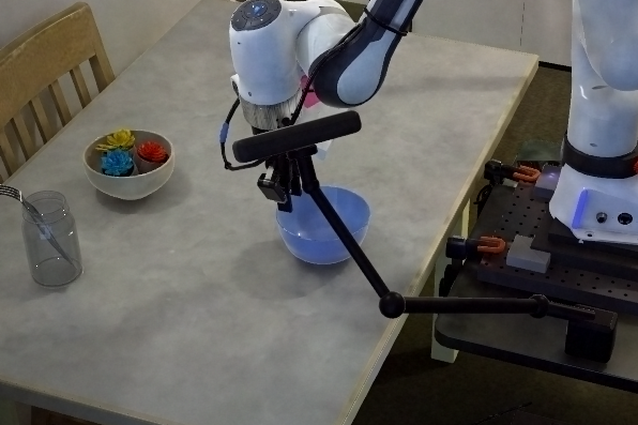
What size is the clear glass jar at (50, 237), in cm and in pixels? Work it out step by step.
Actual size ~ 15.1 cm
Opposite edges: (42, 190), (59, 287)
Apparent size = sqrt((59 - 42)**2 + (287 - 190)**2) = 98 px
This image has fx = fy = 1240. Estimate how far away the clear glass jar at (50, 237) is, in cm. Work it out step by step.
Depth = focal length * actual size / apparent size = 1240 * 15.1 / 98 = 191.1 cm
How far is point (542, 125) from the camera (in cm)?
376.5
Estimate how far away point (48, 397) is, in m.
1.722
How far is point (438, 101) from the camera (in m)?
2.385
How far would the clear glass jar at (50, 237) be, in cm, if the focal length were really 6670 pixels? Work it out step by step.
Depth = focal length * actual size / apparent size = 6670 * 15.1 / 98 = 1027.7 cm
